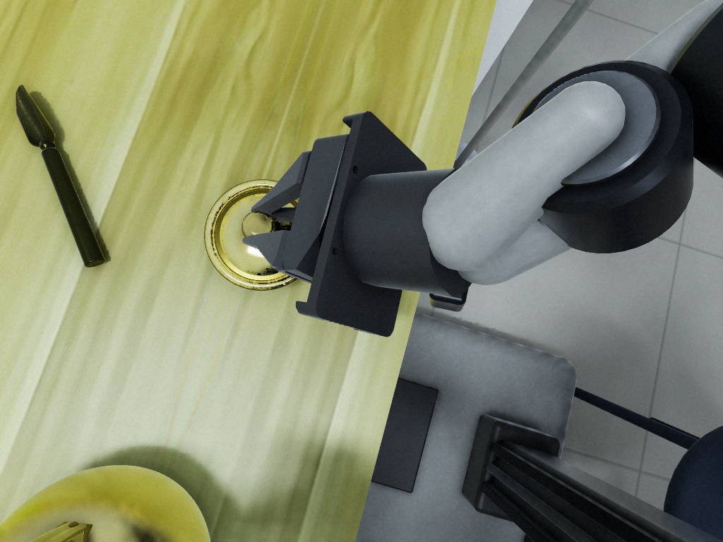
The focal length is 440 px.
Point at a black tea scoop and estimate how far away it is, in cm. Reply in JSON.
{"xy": [87, 247], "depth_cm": 31.3}
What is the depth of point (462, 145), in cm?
115.6
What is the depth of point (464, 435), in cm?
85.8
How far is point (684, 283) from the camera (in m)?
1.165
